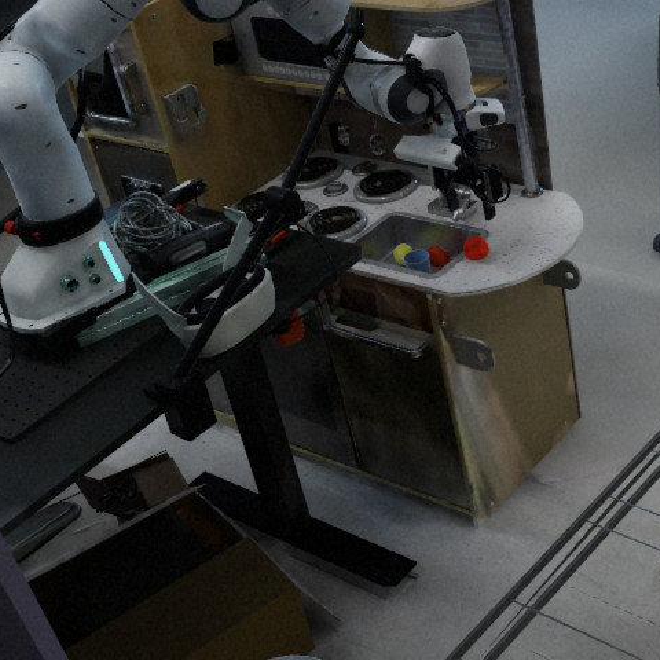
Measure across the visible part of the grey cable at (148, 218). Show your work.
Real size ≈ 11.7 cm
Edge pixels: (114, 233), (174, 207)
Apparent size = sqrt((174 - 114)^2 + (233 - 207)^2) = 65 px
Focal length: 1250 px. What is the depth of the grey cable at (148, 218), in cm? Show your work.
Depth = focal length * real size / apparent size = 1250 * 11.7 / 65 = 225.0 cm
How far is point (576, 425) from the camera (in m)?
2.726
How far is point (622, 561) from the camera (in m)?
2.359
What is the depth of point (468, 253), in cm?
224.7
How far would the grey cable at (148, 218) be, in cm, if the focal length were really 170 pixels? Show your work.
Depth = focal length * real size / apparent size = 170 * 11.7 / 65 = 30.6 cm
